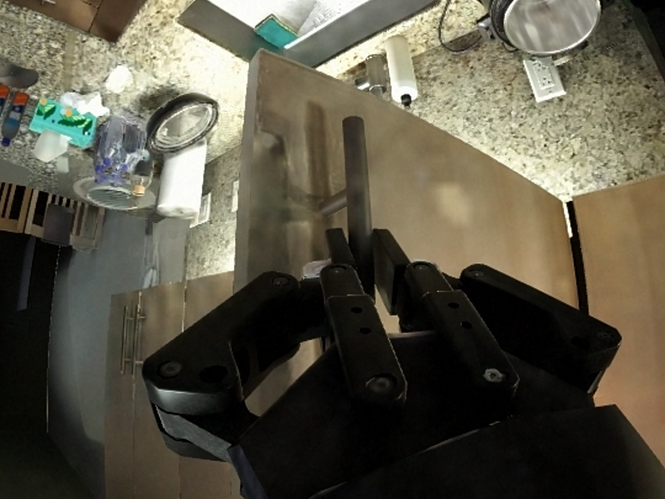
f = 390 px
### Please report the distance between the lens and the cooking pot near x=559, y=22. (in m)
0.620 m

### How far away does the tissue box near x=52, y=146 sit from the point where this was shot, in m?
1.008 m

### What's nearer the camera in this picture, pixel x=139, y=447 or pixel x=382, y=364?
pixel x=382, y=364

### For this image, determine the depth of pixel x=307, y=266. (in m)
0.140 m

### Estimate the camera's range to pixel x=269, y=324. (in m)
0.123 m

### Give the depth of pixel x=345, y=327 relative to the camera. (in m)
0.092 m

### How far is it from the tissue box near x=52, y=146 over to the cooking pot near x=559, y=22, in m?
1.440 m

